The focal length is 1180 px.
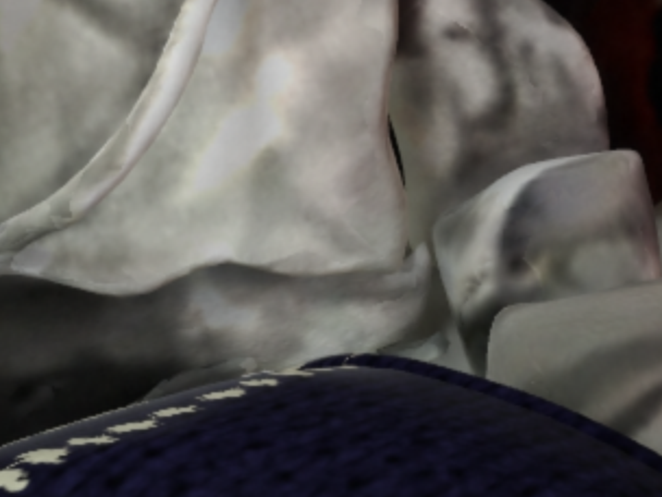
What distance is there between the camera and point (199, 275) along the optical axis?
0.877 feet

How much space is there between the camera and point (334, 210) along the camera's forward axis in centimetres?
25.6

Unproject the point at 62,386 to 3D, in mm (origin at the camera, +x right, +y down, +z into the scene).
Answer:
(-61, 32, 272)

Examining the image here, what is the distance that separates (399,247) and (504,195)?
2.9 cm

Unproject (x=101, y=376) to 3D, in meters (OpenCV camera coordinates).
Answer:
(-0.052, 0.029, 0.272)

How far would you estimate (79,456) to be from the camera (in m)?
0.183

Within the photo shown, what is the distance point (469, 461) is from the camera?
18.1 cm

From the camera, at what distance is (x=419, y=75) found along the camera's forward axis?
0.298m

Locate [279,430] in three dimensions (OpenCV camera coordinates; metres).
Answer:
(-0.008, 0.028, 0.183)

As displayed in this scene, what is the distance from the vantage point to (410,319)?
28.1 centimetres

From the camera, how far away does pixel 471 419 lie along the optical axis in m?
0.192

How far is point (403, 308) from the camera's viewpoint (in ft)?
0.914

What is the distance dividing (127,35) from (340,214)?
5.7 centimetres

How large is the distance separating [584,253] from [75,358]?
11.9 cm

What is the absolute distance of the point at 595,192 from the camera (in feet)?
0.894
